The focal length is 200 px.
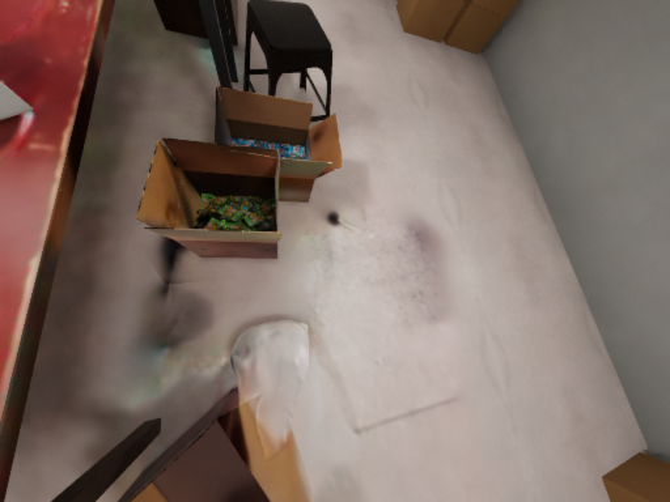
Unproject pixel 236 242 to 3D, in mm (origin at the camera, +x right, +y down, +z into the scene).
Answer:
(-368, -32, 740)

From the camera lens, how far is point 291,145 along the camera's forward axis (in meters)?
1.079

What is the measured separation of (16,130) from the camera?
28.5cm

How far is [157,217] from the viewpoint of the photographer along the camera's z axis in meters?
0.613

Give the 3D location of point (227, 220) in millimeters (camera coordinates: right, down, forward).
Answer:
(-446, -127, 822)

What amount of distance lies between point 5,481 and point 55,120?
0.458 metres

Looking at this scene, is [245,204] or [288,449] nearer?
[288,449]

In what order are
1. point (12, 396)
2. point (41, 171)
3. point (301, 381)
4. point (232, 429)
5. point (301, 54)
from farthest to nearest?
point (301, 54) > point (301, 381) > point (232, 429) > point (41, 171) > point (12, 396)

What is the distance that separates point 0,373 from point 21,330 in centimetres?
4.5

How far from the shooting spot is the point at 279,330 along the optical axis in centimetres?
80.9

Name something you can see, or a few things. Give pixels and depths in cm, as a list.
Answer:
- open cardboard box [162, 208]: 63.3 cm

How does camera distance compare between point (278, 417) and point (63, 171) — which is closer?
point (63, 171)

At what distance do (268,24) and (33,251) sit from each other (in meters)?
1.111

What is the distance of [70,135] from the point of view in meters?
0.301

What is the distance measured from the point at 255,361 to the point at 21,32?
2.875 ft

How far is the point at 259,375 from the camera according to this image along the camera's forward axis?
2.262 ft

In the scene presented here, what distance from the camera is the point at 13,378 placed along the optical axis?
8.77 inches

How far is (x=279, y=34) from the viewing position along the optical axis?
0.827 m
